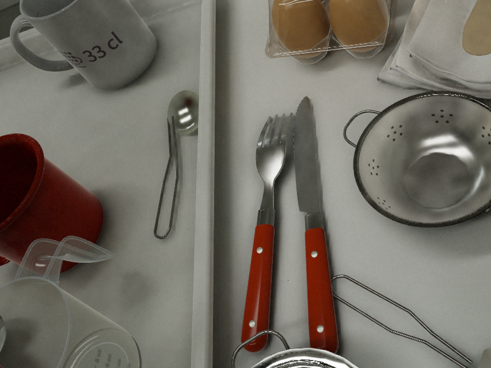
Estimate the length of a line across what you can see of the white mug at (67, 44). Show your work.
True span ~ 13.1 cm
Edge pixels: (12, 44), (156, 44)
Apparent span = 156 - 12 = 144 px
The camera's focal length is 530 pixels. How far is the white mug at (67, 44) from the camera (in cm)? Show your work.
Distance = focal length * true span / apparent span = 530 * 13.1 / 144 = 48.2 cm
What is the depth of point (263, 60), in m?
0.48
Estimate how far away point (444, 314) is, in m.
0.32
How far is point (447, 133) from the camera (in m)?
0.36
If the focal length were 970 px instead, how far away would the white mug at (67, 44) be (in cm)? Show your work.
Distance = focal length * true span / apparent span = 970 * 13.1 / 144 = 88.2 cm
